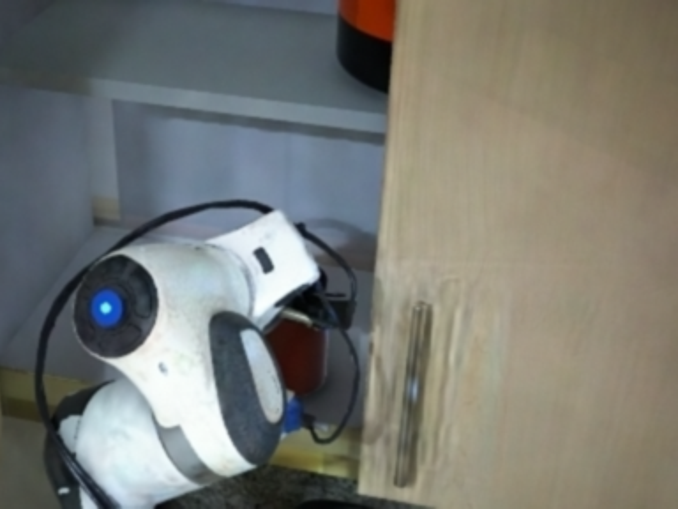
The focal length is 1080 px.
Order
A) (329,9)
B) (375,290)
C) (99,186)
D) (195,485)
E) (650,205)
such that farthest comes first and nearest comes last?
(99,186) → (329,9) → (375,290) → (650,205) → (195,485)

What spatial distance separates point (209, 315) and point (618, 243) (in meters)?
0.338

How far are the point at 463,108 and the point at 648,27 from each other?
0.482 feet

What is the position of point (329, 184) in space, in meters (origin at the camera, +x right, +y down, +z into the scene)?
(-0.011, -0.080, 1.236)

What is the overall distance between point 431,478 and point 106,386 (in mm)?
380

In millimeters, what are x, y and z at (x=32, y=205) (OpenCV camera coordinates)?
(-327, -52, 1147)

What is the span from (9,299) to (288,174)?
339 mm

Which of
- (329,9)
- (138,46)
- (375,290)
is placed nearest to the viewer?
(375,290)

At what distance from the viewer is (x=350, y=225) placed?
1.259 meters

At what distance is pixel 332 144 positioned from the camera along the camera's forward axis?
120.7 centimetres

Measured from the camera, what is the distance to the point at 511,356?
951 millimetres

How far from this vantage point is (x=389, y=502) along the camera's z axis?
148.5cm

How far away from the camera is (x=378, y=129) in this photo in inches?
36.84

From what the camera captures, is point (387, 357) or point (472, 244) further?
point (387, 357)

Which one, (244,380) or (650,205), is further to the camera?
(650,205)

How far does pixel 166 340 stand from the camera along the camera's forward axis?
0.719 m

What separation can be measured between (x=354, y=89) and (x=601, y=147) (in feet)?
0.790

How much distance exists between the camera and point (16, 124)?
1.082 meters

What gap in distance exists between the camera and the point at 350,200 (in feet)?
4.073

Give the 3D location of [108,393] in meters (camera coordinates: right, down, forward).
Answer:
(-0.167, 0.100, 0.780)

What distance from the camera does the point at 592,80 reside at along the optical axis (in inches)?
31.72

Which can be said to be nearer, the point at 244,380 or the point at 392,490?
the point at 244,380

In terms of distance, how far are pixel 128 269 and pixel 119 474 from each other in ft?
0.489
